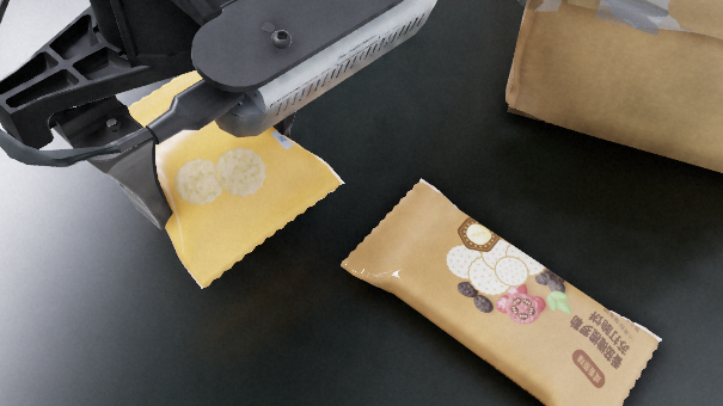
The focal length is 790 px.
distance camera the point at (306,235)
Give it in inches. 15.6 inches.
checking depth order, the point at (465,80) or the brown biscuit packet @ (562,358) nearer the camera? The brown biscuit packet @ (562,358).
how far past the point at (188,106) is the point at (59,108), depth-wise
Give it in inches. 2.0 inches.
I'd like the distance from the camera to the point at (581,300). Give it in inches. 14.4 inches.
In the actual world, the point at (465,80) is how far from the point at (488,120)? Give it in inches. 1.2 inches.
